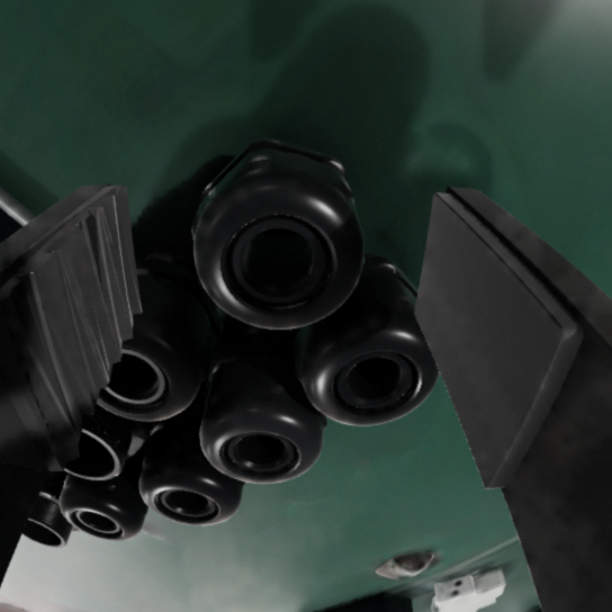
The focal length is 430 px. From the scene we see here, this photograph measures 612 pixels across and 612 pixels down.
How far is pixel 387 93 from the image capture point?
11.5 cm

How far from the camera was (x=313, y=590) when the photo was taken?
0.301 metres

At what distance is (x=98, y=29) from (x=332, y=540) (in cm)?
28.9

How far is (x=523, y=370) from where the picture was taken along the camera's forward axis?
0.150 feet

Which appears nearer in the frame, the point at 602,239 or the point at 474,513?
the point at 602,239

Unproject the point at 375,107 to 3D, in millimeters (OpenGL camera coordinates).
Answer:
(21, 58, -117)

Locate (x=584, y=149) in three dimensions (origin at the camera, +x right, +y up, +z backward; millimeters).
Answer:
(100, 54, -124)

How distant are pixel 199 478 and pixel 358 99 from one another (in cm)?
13.0

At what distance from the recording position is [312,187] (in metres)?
0.084

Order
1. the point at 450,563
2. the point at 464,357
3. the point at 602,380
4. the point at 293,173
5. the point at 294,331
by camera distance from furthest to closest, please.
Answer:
1. the point at 450,563
2. the point at 294,331
3. the point at 293,173
4. the point at 464,357
5. the point at 602,380

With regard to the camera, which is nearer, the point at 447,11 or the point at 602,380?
the point at 602,380

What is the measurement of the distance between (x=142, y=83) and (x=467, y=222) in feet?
0.332

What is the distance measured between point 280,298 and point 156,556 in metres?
0.270

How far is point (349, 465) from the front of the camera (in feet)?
0.669

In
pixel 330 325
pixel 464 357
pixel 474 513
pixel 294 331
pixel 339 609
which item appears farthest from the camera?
pixel 339 609

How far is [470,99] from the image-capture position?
116 mm

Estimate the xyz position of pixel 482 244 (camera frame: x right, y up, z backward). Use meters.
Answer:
(0.025, 0.008, -0.057)

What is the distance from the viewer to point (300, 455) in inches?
4.89

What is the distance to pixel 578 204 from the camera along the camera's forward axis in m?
0.135

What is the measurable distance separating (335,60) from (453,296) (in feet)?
0.266

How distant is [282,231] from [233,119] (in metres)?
0.039

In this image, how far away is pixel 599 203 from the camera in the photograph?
0.135m

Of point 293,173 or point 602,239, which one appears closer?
point 293,173
